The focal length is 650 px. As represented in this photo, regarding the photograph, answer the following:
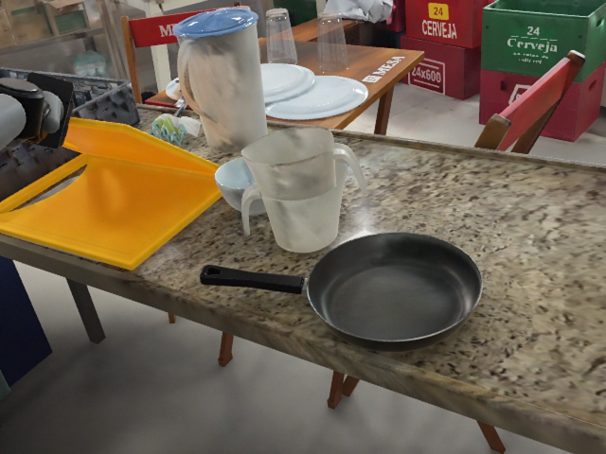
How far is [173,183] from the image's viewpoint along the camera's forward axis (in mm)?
1224

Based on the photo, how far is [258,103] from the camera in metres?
1.318

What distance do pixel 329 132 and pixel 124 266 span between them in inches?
14.90

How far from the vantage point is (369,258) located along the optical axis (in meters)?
0.960

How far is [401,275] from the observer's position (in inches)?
36.55

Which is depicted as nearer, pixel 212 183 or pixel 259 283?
pixel 259 283

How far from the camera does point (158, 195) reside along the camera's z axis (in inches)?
46.82

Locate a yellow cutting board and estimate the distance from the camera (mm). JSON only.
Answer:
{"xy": [109, 137], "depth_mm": 1049}

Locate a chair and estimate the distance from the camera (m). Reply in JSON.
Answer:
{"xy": [529, 113], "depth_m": 1.340}

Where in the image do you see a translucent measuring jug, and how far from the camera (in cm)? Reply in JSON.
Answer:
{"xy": [275, 174], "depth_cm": 92.4}

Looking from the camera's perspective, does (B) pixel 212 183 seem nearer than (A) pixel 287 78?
Yes

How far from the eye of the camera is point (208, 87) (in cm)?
126.4

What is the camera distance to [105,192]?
1.224m

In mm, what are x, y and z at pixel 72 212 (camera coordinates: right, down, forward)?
(-415, -26, 1172)

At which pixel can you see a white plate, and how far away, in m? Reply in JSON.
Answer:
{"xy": [325, 101], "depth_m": 1.486}

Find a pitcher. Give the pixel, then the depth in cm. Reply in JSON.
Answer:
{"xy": [228, 62], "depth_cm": 123.3}

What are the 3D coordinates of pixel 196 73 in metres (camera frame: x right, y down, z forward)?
(-0.206, -0.297, 1.258)

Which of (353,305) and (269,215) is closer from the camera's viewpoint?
(353,305)

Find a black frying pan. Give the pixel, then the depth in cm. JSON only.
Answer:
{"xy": [355, 287], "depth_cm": 91.9}

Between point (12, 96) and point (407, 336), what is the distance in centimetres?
55.8

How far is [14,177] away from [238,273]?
2.069 feet

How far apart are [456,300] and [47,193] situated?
32.62 inches

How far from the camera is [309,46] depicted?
1891mm
